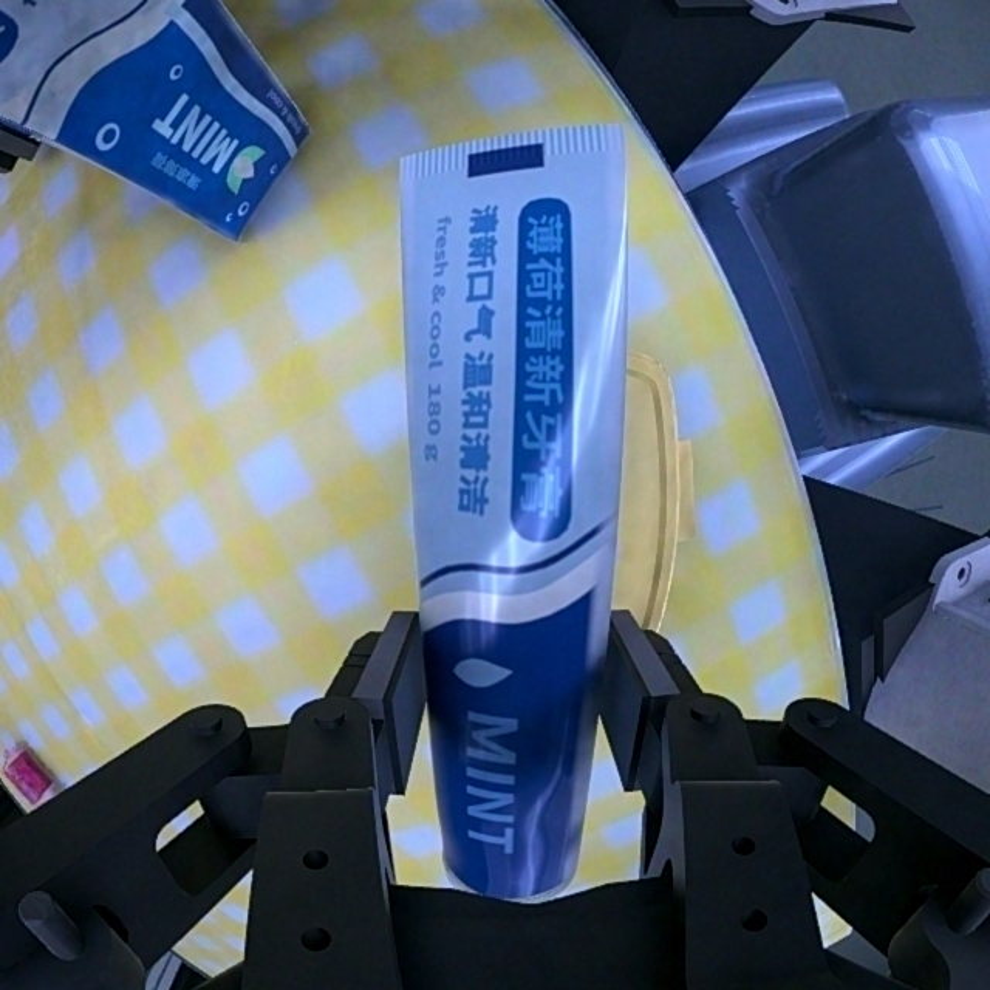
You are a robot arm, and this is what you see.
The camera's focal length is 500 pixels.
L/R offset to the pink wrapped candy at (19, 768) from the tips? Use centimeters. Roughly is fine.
About 37 cm to the left, I think.

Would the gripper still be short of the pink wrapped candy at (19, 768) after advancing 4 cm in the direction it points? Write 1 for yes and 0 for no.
1

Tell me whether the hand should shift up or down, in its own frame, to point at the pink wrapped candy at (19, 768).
Move down.

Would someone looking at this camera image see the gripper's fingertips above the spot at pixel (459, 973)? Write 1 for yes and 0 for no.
1.

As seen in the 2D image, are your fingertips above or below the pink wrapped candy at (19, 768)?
In the 2D image, the fingertips are above the pink wrapped candy at (19, 768).

